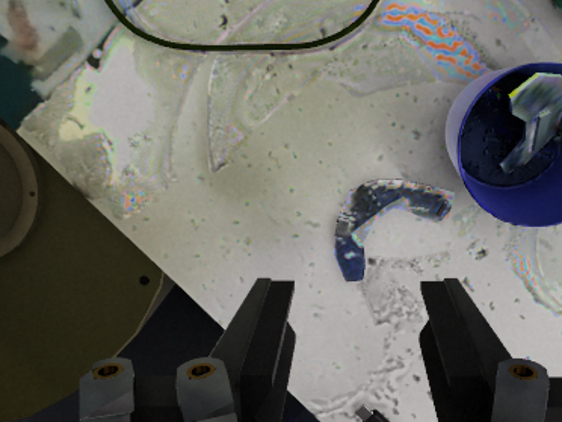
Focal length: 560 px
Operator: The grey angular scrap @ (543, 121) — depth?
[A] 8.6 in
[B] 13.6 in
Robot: A
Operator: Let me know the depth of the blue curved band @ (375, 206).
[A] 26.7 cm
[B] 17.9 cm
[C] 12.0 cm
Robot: A
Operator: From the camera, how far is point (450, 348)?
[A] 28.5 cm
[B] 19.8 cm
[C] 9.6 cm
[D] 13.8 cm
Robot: D
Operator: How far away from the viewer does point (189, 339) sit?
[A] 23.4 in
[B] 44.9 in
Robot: B
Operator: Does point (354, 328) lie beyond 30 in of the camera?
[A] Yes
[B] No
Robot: B
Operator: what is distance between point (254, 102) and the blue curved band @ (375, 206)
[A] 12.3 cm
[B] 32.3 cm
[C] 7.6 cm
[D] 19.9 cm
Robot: C
